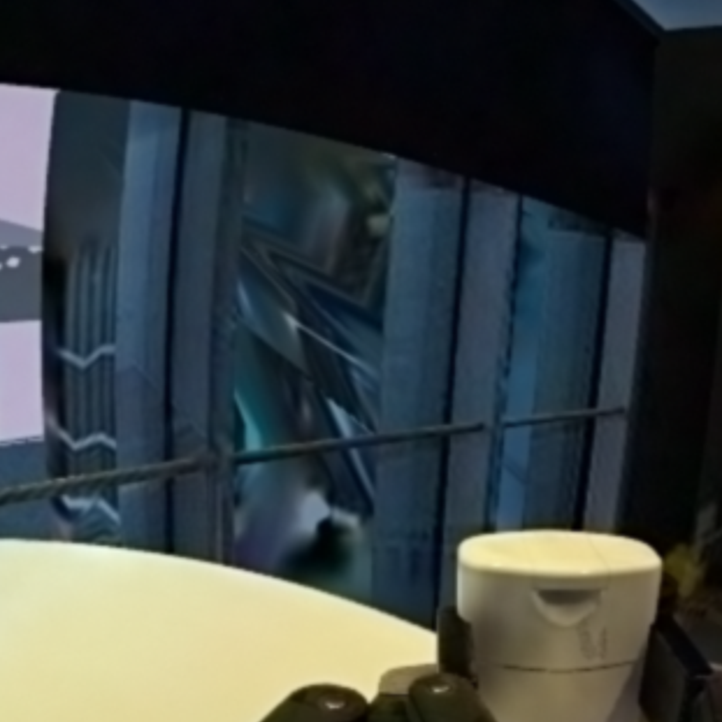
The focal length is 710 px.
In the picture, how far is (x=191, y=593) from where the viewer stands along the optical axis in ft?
1.433

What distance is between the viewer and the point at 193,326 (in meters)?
1.482

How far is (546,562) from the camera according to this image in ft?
0.460

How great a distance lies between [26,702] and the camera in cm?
29.0

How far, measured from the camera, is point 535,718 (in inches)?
5.43

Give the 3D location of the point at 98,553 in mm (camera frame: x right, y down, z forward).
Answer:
(-205, 139, 507)

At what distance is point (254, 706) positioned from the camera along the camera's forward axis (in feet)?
0.983

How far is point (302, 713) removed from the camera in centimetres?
10.2

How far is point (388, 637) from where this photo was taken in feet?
1.240

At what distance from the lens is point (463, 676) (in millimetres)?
118
